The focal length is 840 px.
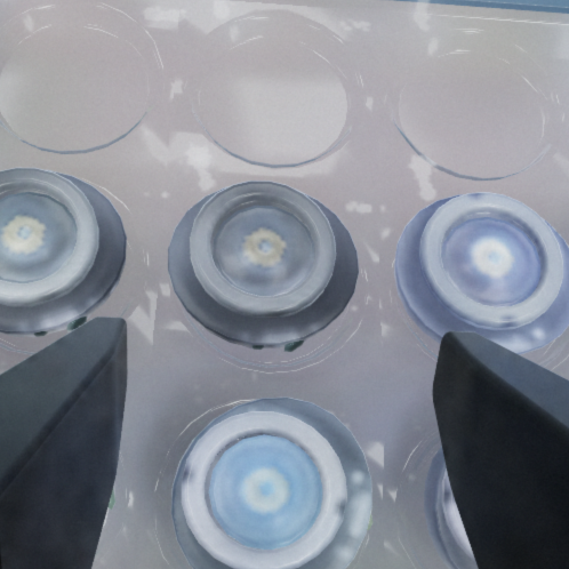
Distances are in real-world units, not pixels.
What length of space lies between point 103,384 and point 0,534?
0.030 m

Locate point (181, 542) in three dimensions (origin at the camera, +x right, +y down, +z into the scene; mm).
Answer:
(-19, 47, 149)

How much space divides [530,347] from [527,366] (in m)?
0.075

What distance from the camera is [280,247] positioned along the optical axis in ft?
0.561

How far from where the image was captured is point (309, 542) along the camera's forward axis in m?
0.148

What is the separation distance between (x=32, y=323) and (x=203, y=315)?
3.4 cm

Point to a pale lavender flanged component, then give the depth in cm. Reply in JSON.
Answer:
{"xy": [459, 280], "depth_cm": 17.4}

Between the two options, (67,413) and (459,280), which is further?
(459,280)

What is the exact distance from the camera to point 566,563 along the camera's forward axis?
8.0cm

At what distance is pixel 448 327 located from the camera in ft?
0.561

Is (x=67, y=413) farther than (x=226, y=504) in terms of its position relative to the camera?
No

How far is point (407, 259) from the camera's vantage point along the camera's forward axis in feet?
0.577

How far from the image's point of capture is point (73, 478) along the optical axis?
0.082 m

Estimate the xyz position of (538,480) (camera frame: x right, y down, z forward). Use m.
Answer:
(0.026, 0.020, 0.085)

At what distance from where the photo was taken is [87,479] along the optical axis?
0.088m

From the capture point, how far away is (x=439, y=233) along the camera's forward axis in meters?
0.176

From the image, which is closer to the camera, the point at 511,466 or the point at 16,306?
the point at 511,466
